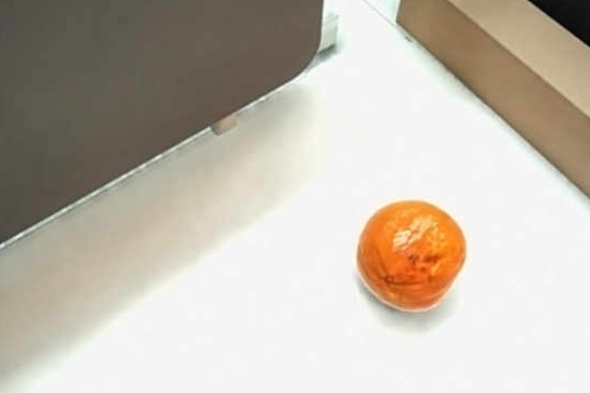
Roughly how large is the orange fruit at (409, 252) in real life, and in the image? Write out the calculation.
Physical span ≈ 7.5 cm
Opposite edges: (385, 302), (434, 204)
Apparent span = √((434 − 385)² + (302 − 204)²) = 110 px
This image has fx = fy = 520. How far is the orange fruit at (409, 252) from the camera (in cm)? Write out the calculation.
Depth = focal length × physical span ÷ apparent span = 520 × 7.5 ÷ 110 = 35.5 cm
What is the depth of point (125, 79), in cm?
35.1
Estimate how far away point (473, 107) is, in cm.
47.3
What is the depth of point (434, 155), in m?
0.450
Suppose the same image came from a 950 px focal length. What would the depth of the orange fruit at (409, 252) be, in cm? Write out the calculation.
Depth = focal length × physical span ÷ apparent span = 950 × 7.5 ÷ 110 = 64.8 cm
